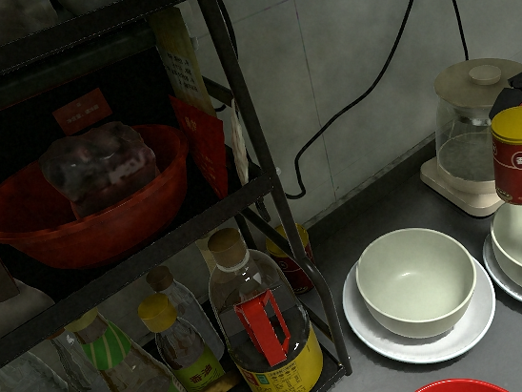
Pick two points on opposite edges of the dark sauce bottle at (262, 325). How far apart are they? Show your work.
Real size ≈ 9.2 cm
Opposite edges: (225, 340), (305, 310)
Size in pixels = √((305 − 225)² + (340 − 310)²) = 85 px
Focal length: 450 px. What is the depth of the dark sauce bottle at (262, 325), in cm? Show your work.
Distance = focal length × real size / size in pixels = 450 × 9.2 / 85 = 48.7 cm
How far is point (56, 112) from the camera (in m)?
0.372
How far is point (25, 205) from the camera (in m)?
0.387
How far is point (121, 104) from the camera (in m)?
0.439
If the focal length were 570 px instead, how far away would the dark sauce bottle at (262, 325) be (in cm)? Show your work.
Distance = focal length × real size / size in pixels = 570 × 9.2 / 85 = 61.7 cm
